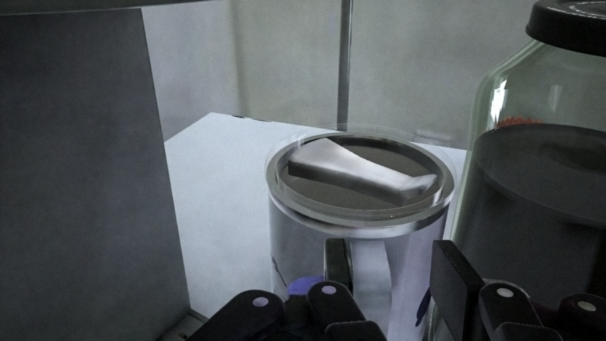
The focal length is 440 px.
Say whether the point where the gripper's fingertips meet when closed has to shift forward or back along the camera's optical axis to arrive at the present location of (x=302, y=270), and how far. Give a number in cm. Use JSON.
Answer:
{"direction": "forward", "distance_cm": 3.2}

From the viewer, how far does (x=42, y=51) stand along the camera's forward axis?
13.2cm

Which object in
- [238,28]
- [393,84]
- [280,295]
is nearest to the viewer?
[280,295]

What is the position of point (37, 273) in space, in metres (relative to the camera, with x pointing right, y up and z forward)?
(-0.090, -0.035, 0.149)

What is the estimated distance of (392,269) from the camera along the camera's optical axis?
18.9 cm

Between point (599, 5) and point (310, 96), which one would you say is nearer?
point (599, 5)

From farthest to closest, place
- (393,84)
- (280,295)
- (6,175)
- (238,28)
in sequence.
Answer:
(238,28) → (393,84) → (280,295) → (6,175)

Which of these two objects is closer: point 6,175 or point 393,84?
point 6,175

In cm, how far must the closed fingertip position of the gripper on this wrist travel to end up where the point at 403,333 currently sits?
6.8

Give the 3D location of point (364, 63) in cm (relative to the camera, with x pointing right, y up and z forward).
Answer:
(11.8, 20.8, 85.3)

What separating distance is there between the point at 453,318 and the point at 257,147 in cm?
34.4

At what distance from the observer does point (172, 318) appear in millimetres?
216

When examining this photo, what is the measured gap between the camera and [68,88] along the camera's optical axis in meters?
0.14

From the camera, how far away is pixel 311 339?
116 millimetres

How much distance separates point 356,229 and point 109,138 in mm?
100

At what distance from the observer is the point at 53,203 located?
14.8cm

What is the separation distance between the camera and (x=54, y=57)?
0.14 metres

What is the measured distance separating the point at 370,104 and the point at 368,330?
0.82m

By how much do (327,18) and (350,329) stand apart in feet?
2.67

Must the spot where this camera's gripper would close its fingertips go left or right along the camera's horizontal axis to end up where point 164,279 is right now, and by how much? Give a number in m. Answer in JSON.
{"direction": "left", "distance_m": 0.095}

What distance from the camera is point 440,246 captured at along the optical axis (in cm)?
15.4

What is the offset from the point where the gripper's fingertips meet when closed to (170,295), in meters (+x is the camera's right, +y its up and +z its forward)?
(-0.095, -0.025, 0.044)

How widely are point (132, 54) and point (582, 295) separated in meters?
0.16

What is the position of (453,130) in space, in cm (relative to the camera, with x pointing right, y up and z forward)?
(28.8, 7.7, 84.8)

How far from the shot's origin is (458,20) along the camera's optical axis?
2.485ft

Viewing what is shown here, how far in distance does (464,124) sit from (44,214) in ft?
2.62
